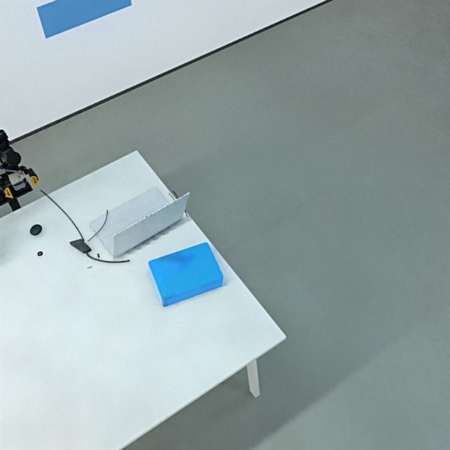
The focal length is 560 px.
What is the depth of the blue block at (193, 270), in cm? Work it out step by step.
Real span ≈ 28.5 cm
Edge pixels: (154, 285), (217, 262)
Span in the image = √((217 - 154)² + (285 - 262)²) = 67 px
Distance from the camera = focal length × real span / span in the image = 560 × 28.5 / 67 = 238.2 cm
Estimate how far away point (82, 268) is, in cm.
247.0
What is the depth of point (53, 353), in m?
2.251
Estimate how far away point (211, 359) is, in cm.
224.8
